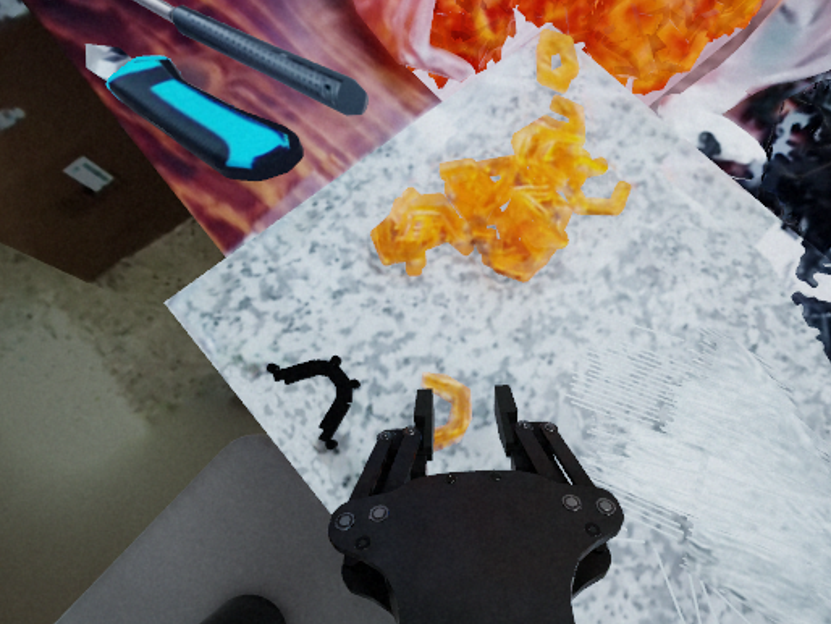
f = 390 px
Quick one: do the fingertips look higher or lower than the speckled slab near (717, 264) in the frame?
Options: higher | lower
lower
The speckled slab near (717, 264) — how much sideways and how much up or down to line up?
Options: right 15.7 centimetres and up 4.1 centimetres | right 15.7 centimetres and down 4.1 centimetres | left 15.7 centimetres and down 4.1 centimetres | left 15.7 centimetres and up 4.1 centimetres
right 15.7 centimetres and up 4.1 centimetres
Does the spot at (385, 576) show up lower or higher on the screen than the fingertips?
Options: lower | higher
lower
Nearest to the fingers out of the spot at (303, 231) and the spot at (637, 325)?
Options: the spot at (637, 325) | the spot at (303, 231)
the spot at (637, 325)
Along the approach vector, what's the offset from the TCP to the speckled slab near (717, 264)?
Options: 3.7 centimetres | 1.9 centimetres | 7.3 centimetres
7.3 centimetres
